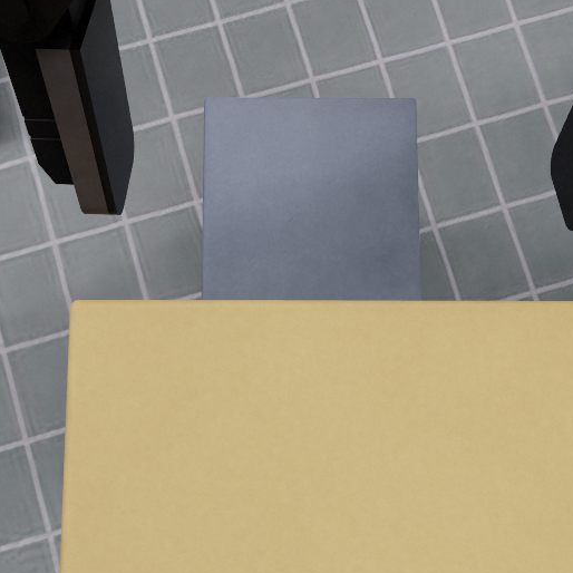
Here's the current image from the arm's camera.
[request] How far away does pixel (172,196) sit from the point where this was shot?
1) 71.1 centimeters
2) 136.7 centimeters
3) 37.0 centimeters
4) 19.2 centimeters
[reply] 3
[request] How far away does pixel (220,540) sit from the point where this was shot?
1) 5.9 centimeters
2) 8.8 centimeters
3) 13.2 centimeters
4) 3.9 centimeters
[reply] 2
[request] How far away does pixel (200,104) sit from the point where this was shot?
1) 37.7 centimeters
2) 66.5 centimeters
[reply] 1
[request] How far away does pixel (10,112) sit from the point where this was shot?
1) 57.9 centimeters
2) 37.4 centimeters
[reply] 2
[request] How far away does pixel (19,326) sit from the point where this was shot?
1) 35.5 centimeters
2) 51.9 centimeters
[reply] 1
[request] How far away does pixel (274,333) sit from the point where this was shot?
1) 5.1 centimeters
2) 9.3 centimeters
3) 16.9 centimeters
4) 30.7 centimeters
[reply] 2
